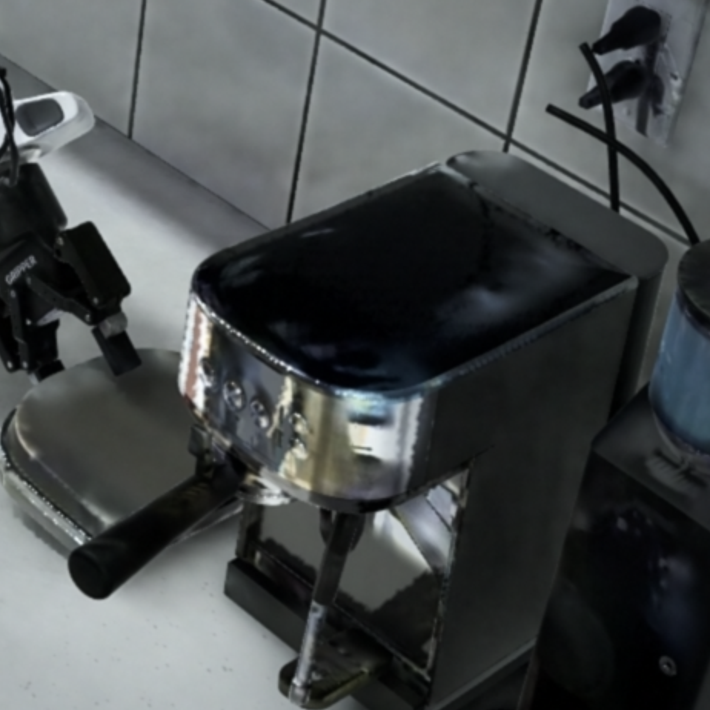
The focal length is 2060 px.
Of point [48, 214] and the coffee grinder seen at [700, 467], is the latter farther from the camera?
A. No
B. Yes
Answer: A.
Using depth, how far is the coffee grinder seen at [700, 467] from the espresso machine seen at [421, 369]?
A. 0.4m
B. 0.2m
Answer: B.
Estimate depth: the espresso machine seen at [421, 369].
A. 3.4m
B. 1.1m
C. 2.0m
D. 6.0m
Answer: B.
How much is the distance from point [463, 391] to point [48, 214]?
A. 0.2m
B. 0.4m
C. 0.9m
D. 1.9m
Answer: B.
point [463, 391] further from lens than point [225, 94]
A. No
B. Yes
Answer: A.
